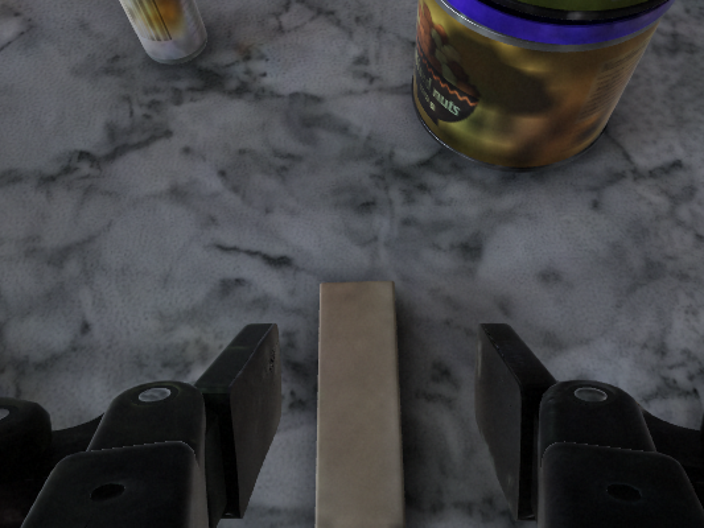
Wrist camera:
1. How far is the can at <569, 90> from the surface at <552, 77>?
1.0 centimeters.
2. How far does the camera sit from the surface at <552, 77>?
17.1 centimeters.
3. Of the can at <569, 90> and the surface at <342, 504>, which sits deeper in the scene?
The can at <569, 90>.
4. Distance of the wooden block at <365, 366> from camera < 40 centimeters? Yes or no?
Yes.
5. Tell me the distance from the camera to the surface at <313, 205>.
21.5 centimeters.
6. Depth check: is the surface at <77, 49> in front of the surface at <66, 349> from the camera's point of view? Yes or no?
No.
7. The surface at <481, 202> and the surface at <20, 93>: which is further from the camera?
The surface at <20, 93>.
8. I need the actual distance from the wooden block at <365, 366> to the surface at <342, 504>, not the on-screen one.
4.0 centimeters.
